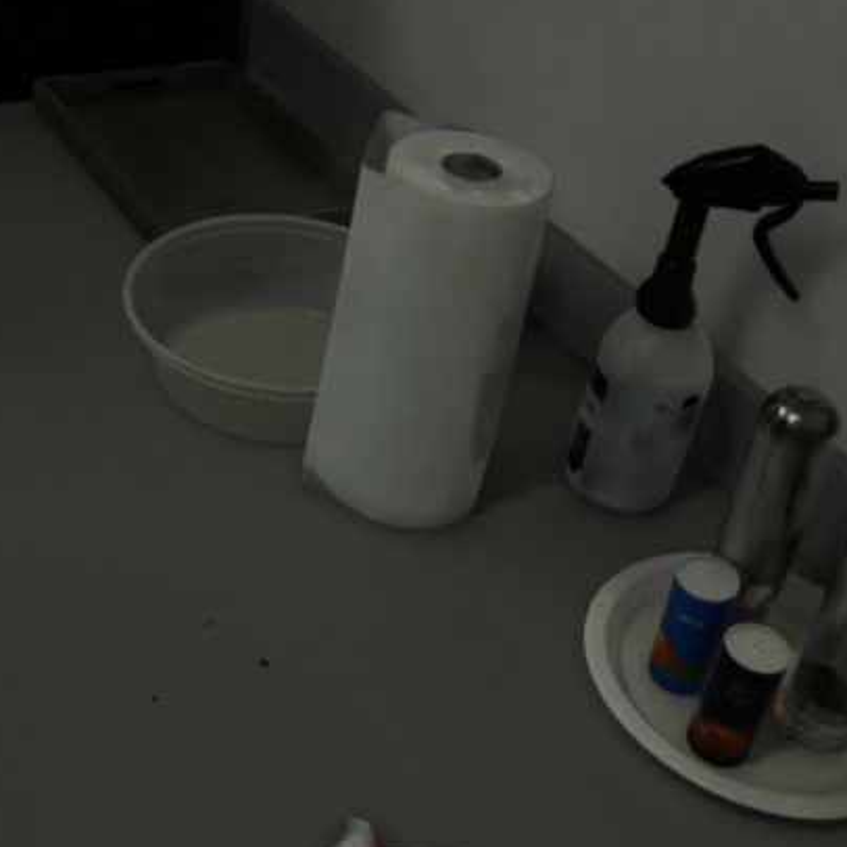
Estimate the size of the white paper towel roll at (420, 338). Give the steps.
Physical size ~ 29.9 cm
Edges: (378, 521), (468, 129)
Size in pixels = sqrt((468 - 378)**2 + (521 - 129)**2) = 402 px
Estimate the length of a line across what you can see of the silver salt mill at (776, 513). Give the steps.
Physical size ~ 4.9 cm
Edges: (730, 498), (806, 523)
Size in pixels = sqrt((806 - 730)**2 + (523 - 498)**2) = 80 px
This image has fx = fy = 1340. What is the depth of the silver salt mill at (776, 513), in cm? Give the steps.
Distance = focal length * physical size / size in pixels = 1340 * 4.9 / 80 = 82.1 cm
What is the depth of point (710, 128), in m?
1.075
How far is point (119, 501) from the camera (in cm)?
98.9
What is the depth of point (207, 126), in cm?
153.4
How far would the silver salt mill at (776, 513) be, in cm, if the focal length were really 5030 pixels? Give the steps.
Distance = focal length * physical size / size in pixels = 5030 * 4.9 / 80 = 308.1 cm
